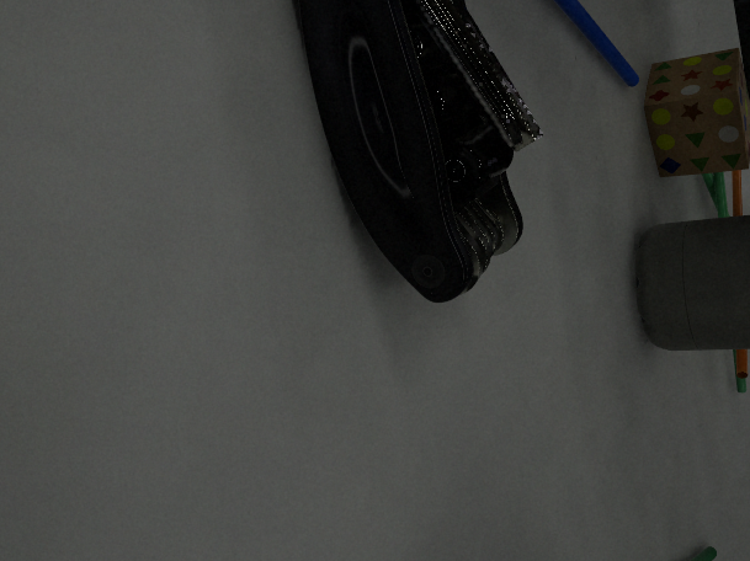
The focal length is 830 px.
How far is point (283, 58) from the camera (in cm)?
17.8
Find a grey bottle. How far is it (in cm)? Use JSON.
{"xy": [679, 290], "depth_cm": 41.6}
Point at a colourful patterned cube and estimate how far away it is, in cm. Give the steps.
Location: (680, 126)
Endpoints: (687, 56), (709, 173)
Span in pixels = sqrt((709 - 687)^2 + (173 - 56)^2) = 119 px
Physical span: about 7.5 cm
Depth = focal length * physical span / span in pixels = 830 * 7.5 / 119 = 52.3 cm
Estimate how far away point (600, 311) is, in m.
0.37
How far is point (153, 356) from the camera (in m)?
0.14
